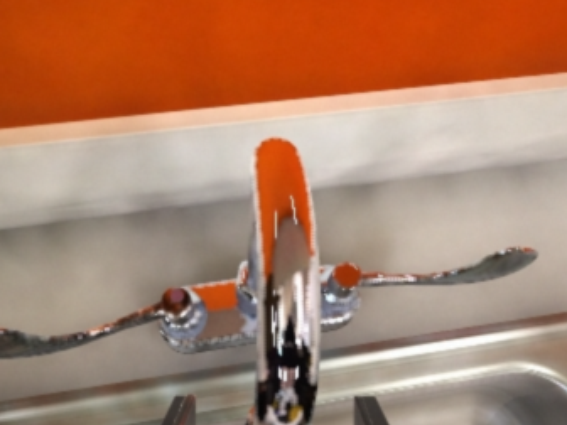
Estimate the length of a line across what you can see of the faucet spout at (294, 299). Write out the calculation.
Real size ~ 1.6 cm
Endpoints: (256, 299), (320, 300)
Apparent size = sqrt((320 - 256)**2 + (300 - 299)**2) = 64 px
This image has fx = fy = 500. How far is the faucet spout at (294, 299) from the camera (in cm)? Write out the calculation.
Distance = focal length * real size / apparent size = 500 * 1.6 / 64 = 12.5 cm
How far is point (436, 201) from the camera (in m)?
0.406
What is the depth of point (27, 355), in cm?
26.6
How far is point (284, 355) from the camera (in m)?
0.121
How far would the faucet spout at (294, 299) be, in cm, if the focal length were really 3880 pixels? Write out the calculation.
Distance = focal length * real size / apparent size = 3880 * 1.6 / 64 = 97.0 cm
